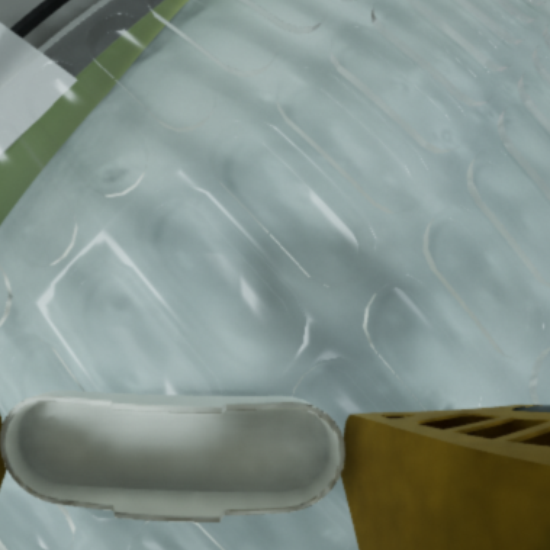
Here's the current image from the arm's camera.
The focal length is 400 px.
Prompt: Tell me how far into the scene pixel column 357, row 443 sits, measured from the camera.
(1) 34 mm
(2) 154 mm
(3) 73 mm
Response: (3) 73 mm

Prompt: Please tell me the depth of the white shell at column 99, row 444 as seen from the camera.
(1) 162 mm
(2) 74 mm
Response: (2) 74 mm

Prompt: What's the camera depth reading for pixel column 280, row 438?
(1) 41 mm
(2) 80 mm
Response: (2) 80 mm

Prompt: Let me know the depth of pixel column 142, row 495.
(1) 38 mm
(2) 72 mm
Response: (2) 72 mm

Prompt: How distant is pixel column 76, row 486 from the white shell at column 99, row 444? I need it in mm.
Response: 11 mm.

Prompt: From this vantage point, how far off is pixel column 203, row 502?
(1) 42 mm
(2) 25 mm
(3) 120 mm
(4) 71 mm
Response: (4) 71 mm

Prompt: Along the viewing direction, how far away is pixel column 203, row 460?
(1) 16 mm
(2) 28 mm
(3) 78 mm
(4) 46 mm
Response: (3) 78 mm

